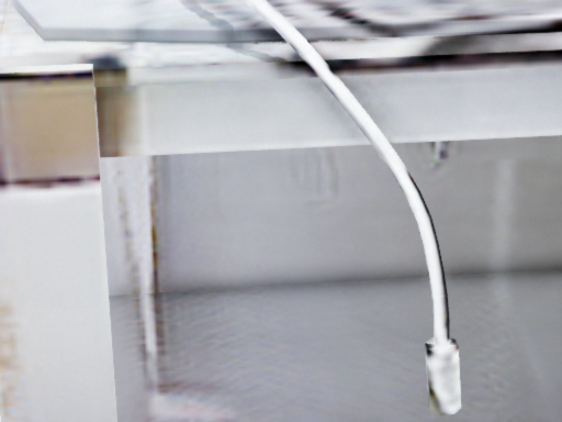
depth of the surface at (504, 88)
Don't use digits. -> Forty-one centimetres
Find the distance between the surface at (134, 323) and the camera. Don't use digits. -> Seventy-three centimetres
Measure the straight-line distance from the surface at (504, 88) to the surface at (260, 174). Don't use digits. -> Thirty-three centimetres
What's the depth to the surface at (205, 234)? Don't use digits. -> Seventy-five centimetres
